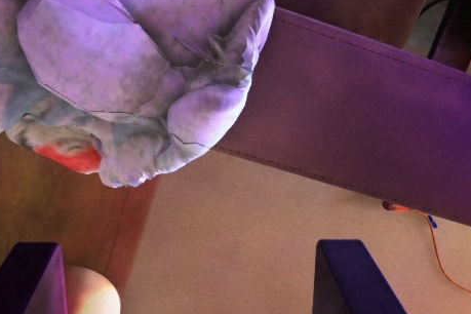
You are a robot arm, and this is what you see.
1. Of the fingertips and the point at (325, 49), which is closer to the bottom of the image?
The fingertips.
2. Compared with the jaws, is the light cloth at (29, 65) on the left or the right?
Left.
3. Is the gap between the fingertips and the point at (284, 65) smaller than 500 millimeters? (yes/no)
Yes.
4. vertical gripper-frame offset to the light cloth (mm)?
5 millimeters up.
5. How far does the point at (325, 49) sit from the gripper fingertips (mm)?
224 millimeters.
